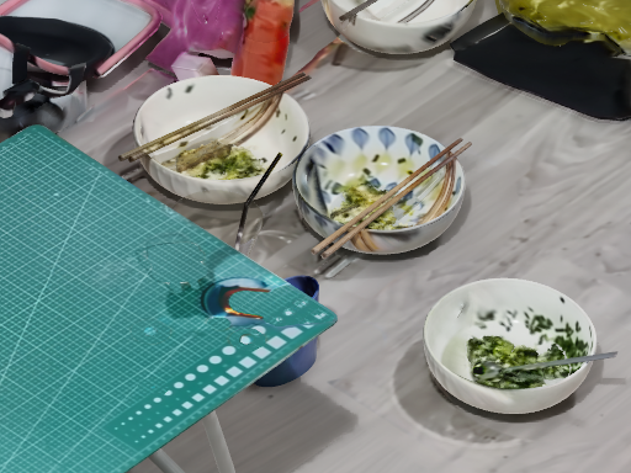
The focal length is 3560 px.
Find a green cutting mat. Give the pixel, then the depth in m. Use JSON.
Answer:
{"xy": [28, 281], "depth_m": 3.423}

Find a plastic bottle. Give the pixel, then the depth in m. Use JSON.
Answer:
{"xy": [263, 8], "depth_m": 4.105}

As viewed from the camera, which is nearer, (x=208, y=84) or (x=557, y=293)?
(x=557, y=293)

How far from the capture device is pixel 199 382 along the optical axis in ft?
10.88

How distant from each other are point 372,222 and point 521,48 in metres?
0.39

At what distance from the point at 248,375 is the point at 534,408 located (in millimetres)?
473

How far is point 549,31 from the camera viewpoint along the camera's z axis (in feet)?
13.93

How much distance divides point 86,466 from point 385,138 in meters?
0.91

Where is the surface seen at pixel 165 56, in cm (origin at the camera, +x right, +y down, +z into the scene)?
(-17.5, -21.1, 417.0)

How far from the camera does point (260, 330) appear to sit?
3.38 metres

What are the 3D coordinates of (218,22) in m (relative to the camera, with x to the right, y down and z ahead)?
(-0.111, -0.245, 4.093)

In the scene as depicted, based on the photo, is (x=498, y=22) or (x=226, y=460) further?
(x=498, y=22)

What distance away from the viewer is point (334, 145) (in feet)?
13.15

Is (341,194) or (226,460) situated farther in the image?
(341,194)

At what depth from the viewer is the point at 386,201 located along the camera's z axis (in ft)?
13.10

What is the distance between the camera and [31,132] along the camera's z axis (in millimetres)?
3606

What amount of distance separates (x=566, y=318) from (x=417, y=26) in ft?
1.67

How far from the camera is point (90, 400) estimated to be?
10.802 ft

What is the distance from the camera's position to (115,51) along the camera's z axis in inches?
162.58

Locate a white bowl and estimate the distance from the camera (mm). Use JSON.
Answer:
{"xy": [504, 302], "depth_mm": 3822}
